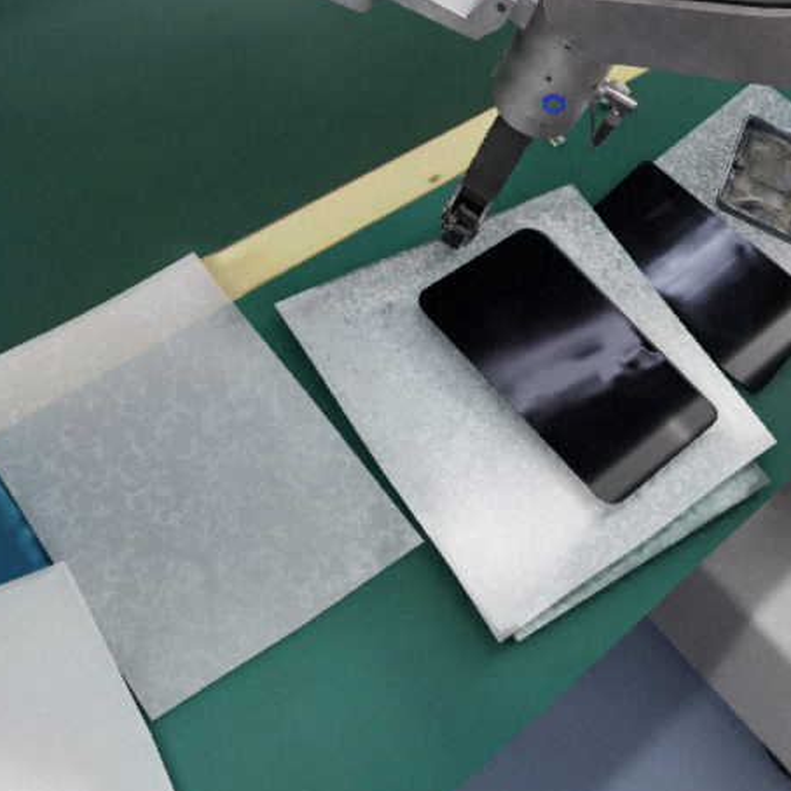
**Question:** Quick check: width of the grey translucent sheet at (x=165, y=435)? In cm, please.
**Answer:** 19.2 centimeters

**Question:** How long would the black phone at (x=522, y=322) be if I held it up to a ruler? In cm, please.
**Answer:** 19.7 centimeters

**Question:** Next, the distance between the black phone at (x=522, y=322) and the grey translucent sheet at (x=165, y=435). In cm, please.
**Answer:** 25.0 centimeters

**Question:** Looking at this photo, what's the depth of the black phone at (x=522, y=322)? In cm, please.
**Answer:** 76.1 centimeters

